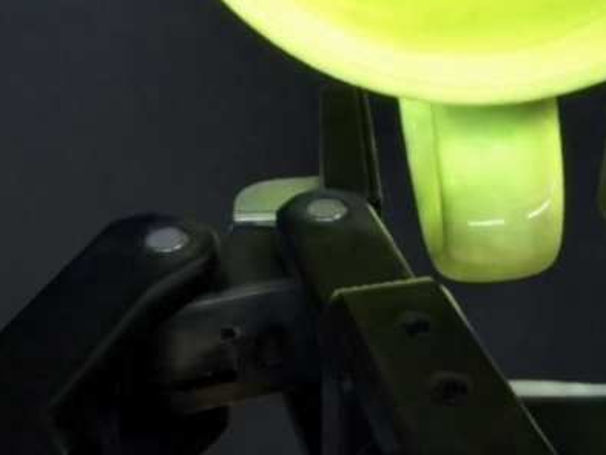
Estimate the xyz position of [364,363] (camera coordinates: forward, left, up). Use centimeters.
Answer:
(9.4, -0.5, -1.2)

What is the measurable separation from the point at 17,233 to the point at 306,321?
0.125 meters

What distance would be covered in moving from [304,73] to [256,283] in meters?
0.109

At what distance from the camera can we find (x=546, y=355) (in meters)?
0.244

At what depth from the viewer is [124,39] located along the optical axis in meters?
0.220

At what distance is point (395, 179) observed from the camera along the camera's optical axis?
23.0 centimetres

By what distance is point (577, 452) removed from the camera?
93 millimetres

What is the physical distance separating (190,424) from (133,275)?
2.3cm

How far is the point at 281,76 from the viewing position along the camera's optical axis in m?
0.223

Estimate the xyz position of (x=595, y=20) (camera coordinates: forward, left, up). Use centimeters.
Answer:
(13.5, -3.7, 2.6)

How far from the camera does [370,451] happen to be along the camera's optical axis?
95mm

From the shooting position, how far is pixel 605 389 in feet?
0.333

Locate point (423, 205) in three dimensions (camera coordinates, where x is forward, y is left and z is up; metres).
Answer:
(0.192, -0.022, 0.004)

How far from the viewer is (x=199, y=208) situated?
232 millimetres

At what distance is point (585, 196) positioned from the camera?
9.16 inches
